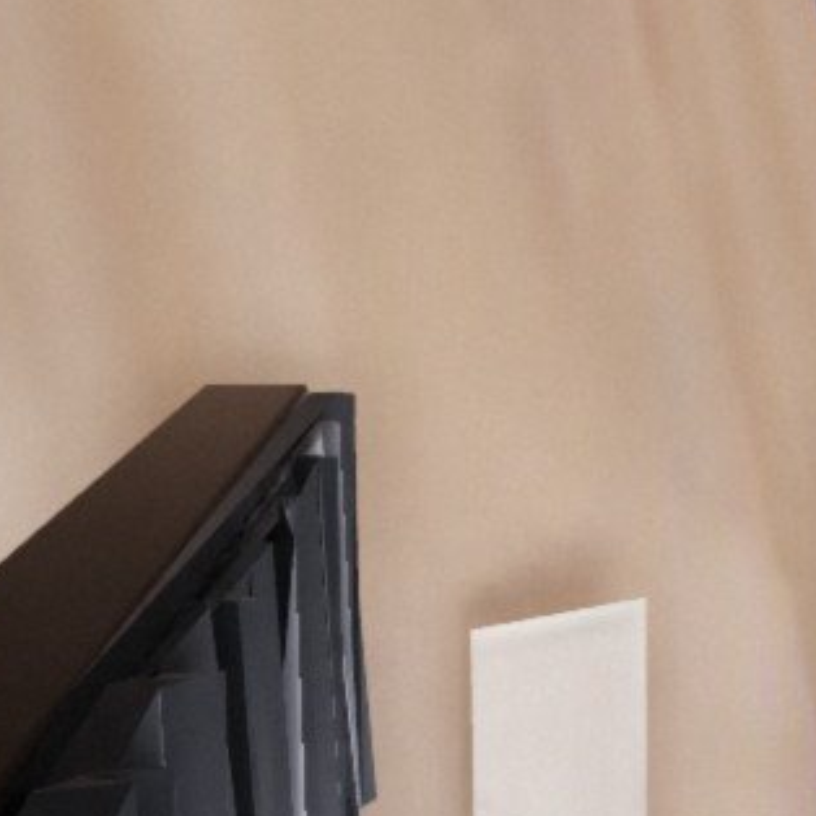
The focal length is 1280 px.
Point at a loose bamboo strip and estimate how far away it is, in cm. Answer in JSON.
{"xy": [580, 708], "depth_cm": 9.4}
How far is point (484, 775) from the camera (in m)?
0.096
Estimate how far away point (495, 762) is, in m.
0.096
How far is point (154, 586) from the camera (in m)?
0.050
